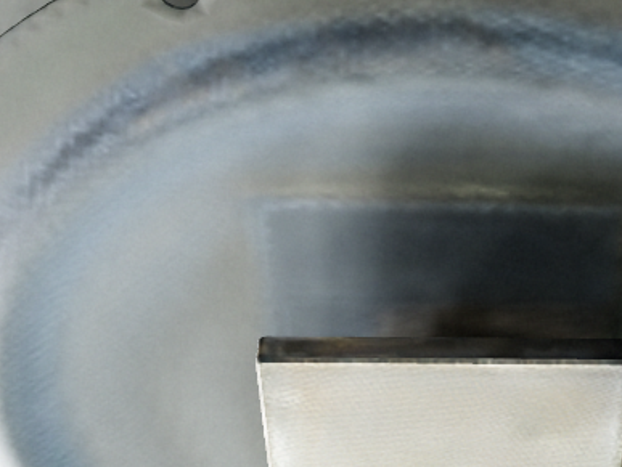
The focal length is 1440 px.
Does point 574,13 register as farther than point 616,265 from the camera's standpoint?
No

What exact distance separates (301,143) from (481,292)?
28mm

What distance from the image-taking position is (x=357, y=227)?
0.509ft

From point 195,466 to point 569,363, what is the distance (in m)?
0.059

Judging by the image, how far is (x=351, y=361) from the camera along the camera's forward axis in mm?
148

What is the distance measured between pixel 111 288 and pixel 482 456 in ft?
0.149

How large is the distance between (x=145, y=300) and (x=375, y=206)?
3.0cm

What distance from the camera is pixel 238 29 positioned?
13.8cm

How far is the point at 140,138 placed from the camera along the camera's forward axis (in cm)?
14.5

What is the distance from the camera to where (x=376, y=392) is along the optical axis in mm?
151

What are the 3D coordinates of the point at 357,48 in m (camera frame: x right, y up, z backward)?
(0.004, 0.018, -0.136)

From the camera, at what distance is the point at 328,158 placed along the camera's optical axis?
0.148 meters

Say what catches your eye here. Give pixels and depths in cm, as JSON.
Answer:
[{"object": "round grey metal disc", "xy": [476, 410], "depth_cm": 15.2}]

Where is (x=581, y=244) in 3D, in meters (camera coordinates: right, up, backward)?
(0.029, -0.001, -0.154)

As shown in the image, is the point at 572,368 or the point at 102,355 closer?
the point at 572,368

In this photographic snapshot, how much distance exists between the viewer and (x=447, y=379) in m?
0.149

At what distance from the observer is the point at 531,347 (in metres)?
0.148
